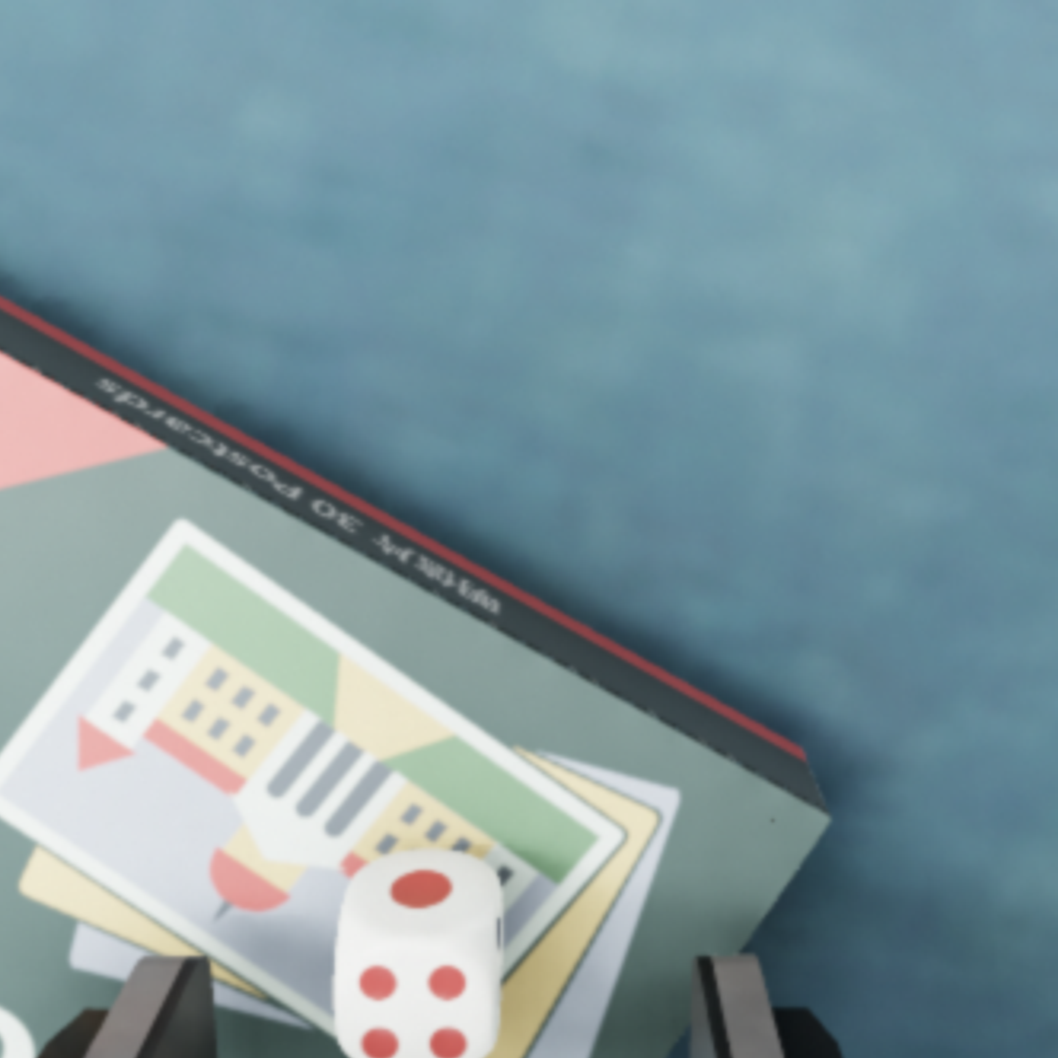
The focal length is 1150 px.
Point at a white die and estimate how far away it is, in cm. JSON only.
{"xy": [406, 922], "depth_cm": 12.0}
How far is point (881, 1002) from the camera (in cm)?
15.8
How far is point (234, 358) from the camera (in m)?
0.14
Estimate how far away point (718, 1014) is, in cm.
11.7
